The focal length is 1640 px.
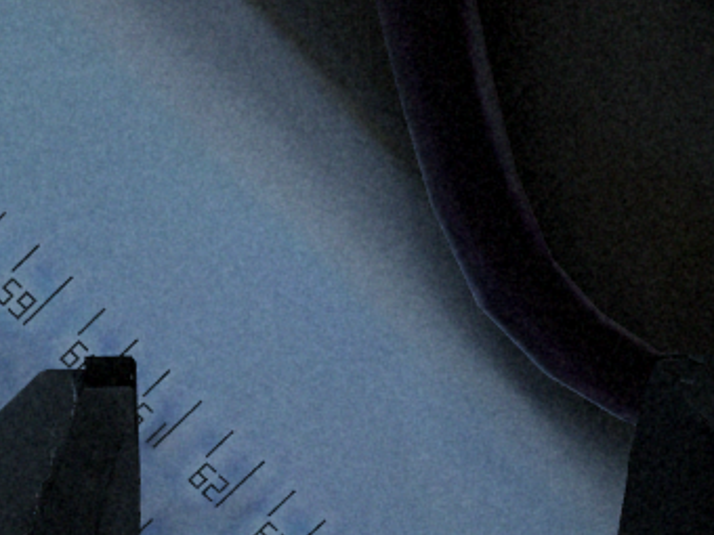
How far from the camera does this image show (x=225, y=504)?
0.621 feet

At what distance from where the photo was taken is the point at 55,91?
177 mm

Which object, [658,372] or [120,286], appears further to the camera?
[120,286]

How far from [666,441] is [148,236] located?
4.17 inches

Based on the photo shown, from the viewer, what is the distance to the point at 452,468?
19.2cm

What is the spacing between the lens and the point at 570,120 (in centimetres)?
18.5

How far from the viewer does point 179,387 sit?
0.609 feet

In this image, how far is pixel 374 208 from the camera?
0.604 ft

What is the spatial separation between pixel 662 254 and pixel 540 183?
17 mm

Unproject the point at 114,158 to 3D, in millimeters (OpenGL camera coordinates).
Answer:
(-27, 12, -179)

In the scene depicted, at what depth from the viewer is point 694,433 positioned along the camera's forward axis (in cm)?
7.9

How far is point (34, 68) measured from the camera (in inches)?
6.92

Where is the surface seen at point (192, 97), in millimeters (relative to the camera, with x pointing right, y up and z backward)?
(-18, 19, -179)

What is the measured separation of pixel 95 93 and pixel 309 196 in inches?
1.03

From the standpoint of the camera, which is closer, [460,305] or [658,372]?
[658,372]

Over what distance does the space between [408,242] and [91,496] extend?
0.395ft

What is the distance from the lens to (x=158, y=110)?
7.03 inches

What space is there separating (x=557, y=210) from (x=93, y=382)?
0.11m

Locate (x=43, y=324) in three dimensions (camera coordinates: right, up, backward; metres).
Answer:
(-0.035, -0.006, -0.182)
